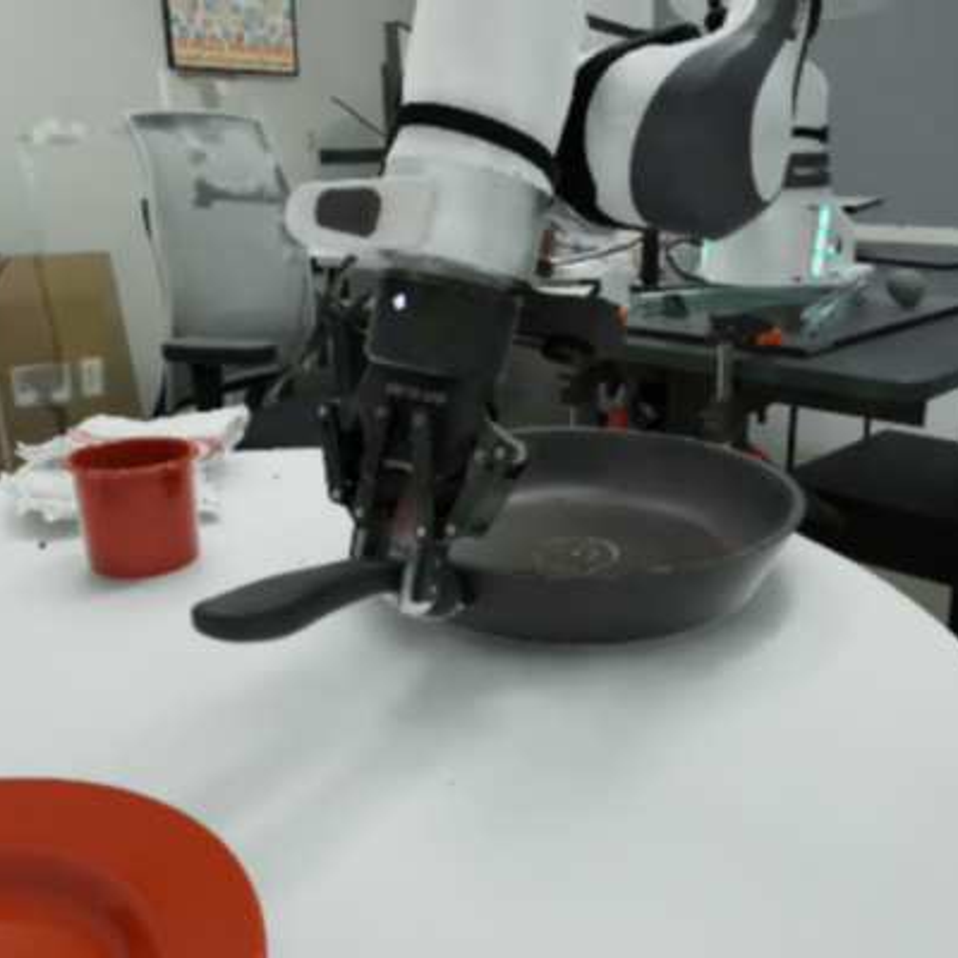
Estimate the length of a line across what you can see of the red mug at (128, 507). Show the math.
True size ≈ 8.0 cm
Endpoints: (77, 509), (198, 506)
Size in pixels = √((198 − 77)² + (509 − 506)²) = 121 px
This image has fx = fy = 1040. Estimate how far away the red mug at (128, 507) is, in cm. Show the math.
Distance = focal length × true size ÷ size in pixels = 1040 × 8.0 ÷ 121 = 68.8 cm
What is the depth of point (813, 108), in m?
1.110
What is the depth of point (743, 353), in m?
1.069
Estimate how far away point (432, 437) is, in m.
0.528
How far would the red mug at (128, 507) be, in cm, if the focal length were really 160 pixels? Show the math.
Distance = focal length × true size ÷ size in pixels = 160 × 8.0 ÷ 121 = 10.6 cm
